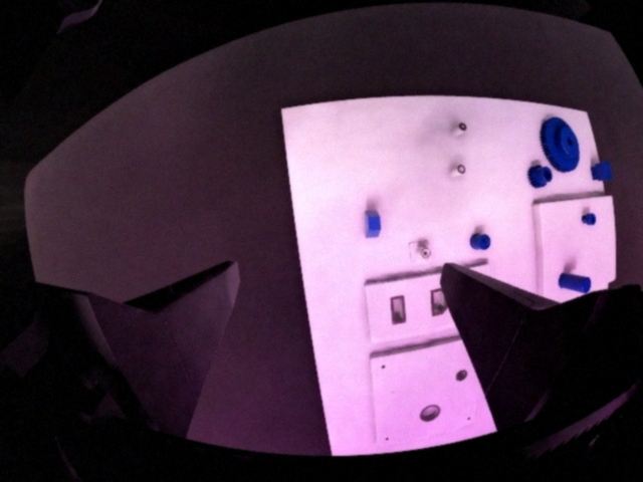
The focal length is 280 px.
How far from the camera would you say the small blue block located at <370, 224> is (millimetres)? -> 198
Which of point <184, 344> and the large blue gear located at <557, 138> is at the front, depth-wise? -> point <184, 344>
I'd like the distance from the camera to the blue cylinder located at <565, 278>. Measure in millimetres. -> 197
